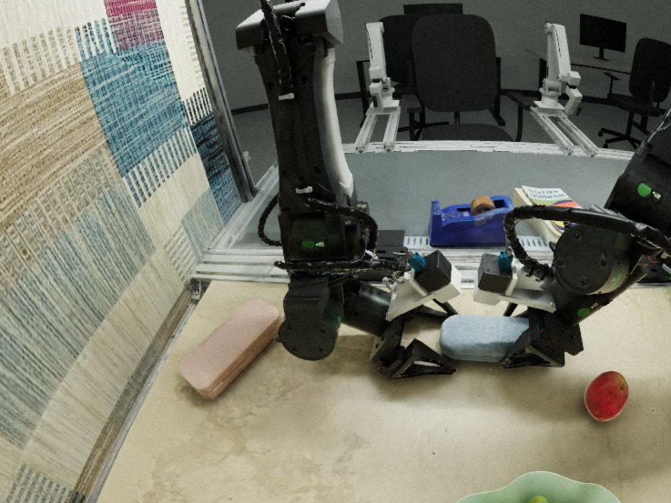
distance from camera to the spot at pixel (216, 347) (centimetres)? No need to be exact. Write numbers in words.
forty-five centimetres

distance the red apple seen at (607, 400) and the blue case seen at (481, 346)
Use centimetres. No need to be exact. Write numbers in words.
seventeen centimetres

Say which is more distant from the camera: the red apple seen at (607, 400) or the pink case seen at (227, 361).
the pink case

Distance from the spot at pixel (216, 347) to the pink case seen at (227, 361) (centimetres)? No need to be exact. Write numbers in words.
three centimetres

